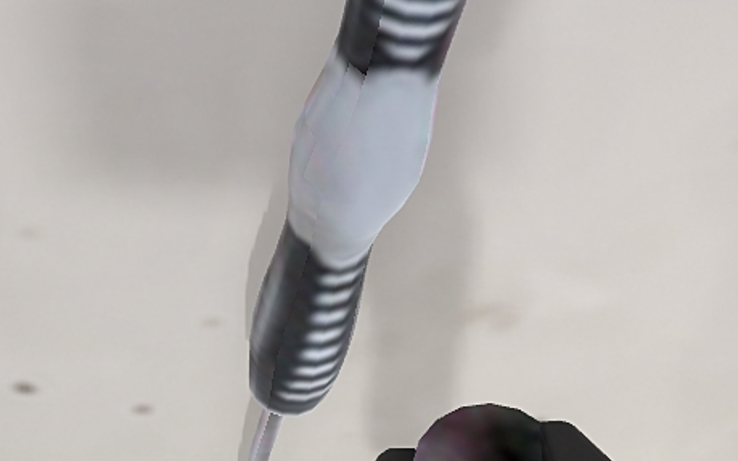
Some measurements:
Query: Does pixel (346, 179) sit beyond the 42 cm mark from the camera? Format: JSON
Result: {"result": false}
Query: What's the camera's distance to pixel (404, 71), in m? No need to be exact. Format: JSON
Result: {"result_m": 0.17}
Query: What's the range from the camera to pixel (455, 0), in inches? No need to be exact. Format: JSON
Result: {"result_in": 6}
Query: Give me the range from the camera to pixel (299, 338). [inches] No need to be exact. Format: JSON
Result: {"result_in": 8}
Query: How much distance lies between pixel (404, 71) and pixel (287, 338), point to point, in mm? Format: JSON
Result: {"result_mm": 47}
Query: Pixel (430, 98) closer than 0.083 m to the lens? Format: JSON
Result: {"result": false}
